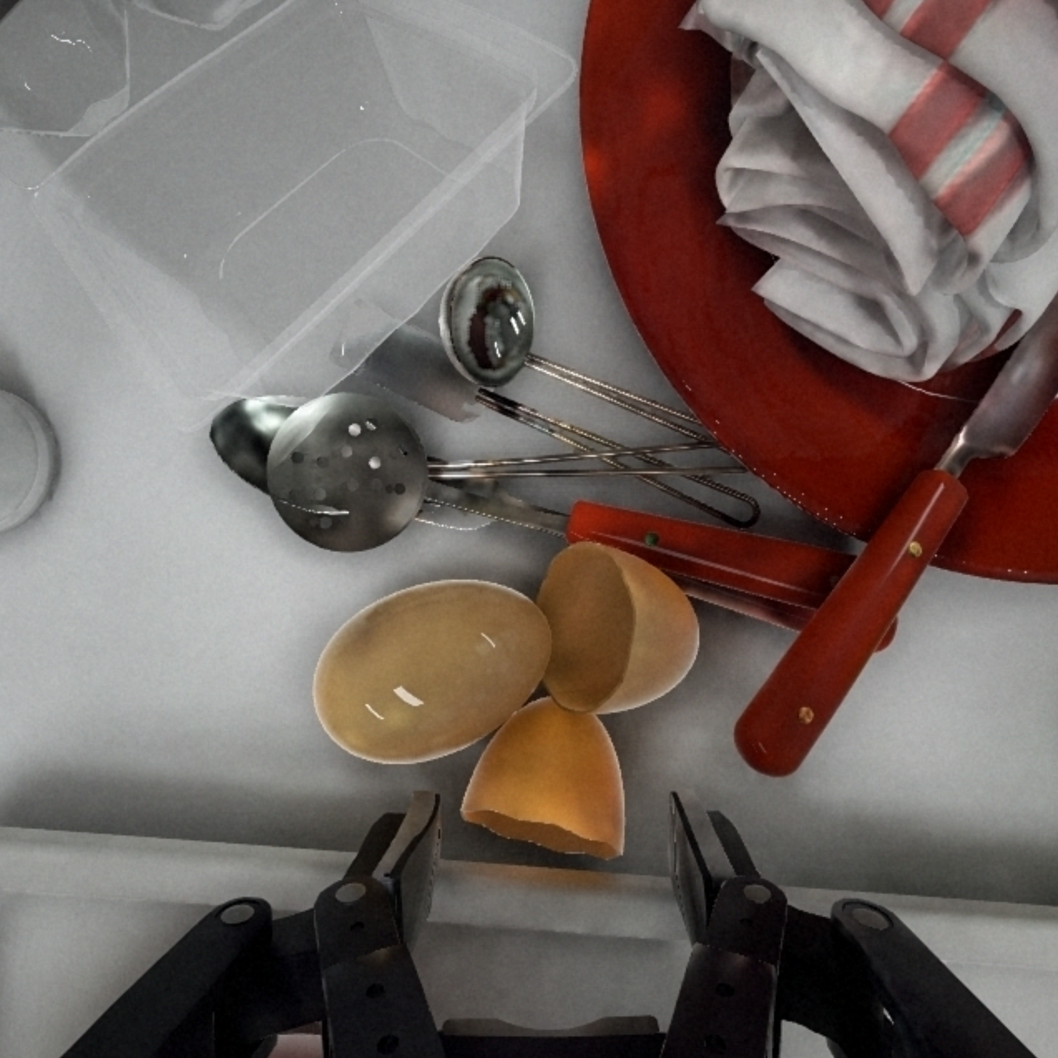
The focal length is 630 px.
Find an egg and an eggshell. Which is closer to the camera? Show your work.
Egg: at (454, 651), depth ≈ 14.8 cm
Eggshell: at (598, 653), depth ≈ 18.7 cm
Comparison: 14.8 < 18.7
Closer to the camera: egg
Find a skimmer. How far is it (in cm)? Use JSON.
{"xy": [323, 434], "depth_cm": 18.4}
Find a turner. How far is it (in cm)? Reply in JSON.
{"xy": [421, 371], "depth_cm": 19.0}
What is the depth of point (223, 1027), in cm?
10.4
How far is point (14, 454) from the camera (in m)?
0.18
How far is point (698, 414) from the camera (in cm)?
16.8
